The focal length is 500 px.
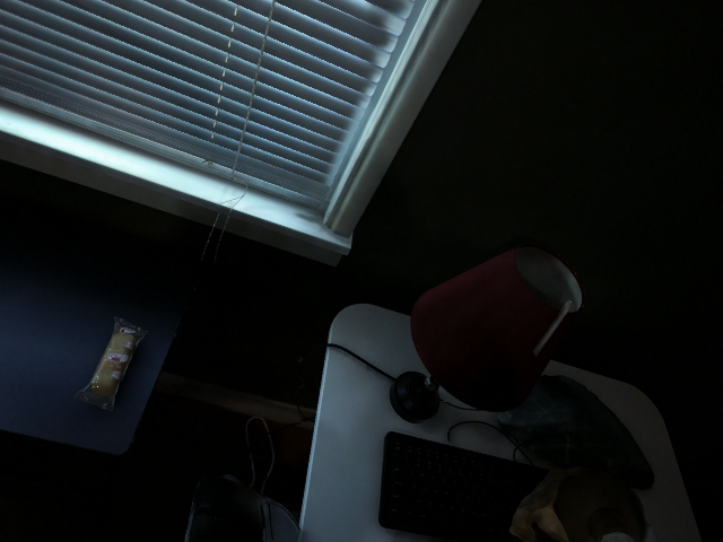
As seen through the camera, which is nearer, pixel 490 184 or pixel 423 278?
pixel 490 184

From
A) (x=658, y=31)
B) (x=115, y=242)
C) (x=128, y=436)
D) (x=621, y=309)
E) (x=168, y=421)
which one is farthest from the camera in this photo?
(x=168, y=421)

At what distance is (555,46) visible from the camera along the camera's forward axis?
59.4 cm

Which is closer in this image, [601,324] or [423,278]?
[423,278]

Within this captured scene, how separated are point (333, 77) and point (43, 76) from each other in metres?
0.40

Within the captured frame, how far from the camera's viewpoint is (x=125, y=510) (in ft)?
4.05

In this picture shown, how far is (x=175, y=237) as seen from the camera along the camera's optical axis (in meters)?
0.93

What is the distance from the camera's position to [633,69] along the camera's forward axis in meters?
0.61

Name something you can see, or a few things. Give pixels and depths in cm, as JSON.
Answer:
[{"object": "red lamp", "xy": [472, 324], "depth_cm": 60.9}, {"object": "wrapped cake", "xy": [99, 385], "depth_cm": 71.4}]

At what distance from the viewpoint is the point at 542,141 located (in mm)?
696

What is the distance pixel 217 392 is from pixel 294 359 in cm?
29.7

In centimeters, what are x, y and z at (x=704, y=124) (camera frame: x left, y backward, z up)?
(-45.2, -65.4, 19.3)

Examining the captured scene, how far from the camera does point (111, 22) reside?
617 millimetres

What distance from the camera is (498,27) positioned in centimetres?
58.2

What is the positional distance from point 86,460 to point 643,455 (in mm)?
1292

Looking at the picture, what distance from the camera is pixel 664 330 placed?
101.1 cm

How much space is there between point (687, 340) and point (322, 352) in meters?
0.79

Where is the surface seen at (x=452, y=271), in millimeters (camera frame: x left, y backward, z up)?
(-170, -929, -1)
